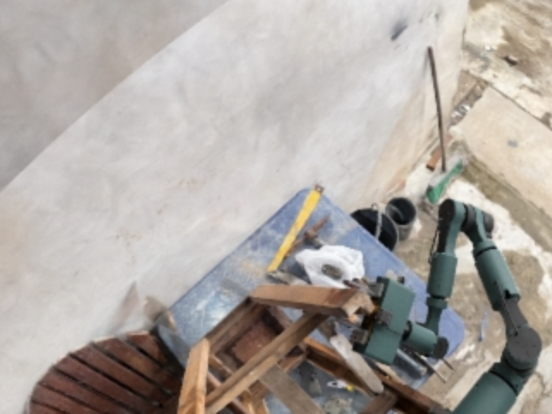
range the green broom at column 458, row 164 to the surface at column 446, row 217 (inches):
59.2
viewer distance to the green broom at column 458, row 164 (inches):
90.9
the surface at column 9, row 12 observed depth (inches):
23.9
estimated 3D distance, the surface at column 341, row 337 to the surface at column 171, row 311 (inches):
29.5
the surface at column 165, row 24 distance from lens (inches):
33.7
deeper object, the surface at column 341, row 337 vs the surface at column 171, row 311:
surface at column 171, row 311
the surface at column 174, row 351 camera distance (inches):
56.3
